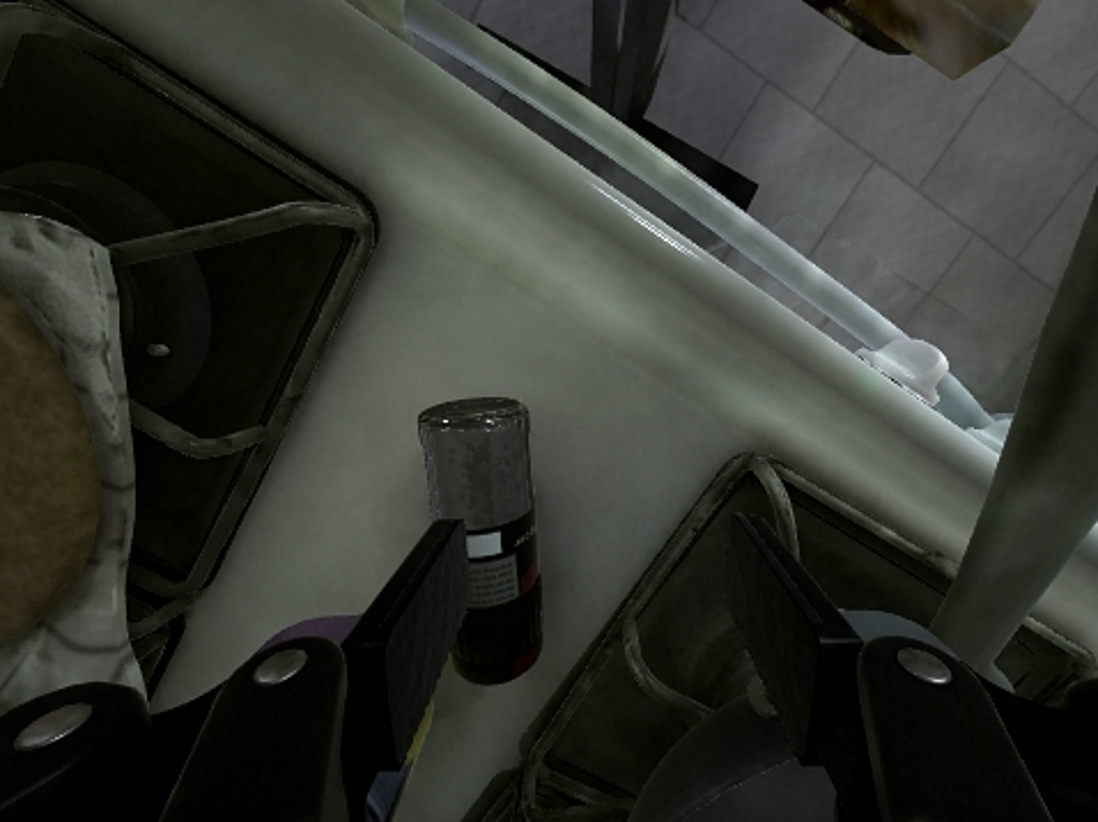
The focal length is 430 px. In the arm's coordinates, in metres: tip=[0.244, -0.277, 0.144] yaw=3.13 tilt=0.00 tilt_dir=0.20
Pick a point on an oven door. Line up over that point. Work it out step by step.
Oven door: pixel (462, 47)
Spot straight below the gripper: (595, 428)
Offset right in the image: about -0.085 m
Offset up in the image: about 0.220 m
Image right, in the arm's axes = (cos(yaw), sin(yaw)) = (cos(3.13), sin(3.13)) = (-1.000, 0.012)
Image up, in the arm's axes = (-sin(yaw), cos(yaw)) = (-0.012, -1.000)
Move = offset right * image right + offset up * image up = -0.085 * (-1.000, 0.012) + 0.220 * (-0.012, -1.000) = (0.082, -0.221) m
Goal = tip + move = (0.244, -0.277) + (0.082, -0.221) = (0.326, -0.498) m
Length of the move = sqrt(0.082^2 + (-0.221)^2) = 0.236 m
Already lined up (within 0.02 m)? 0.236 >= 0.02, so no
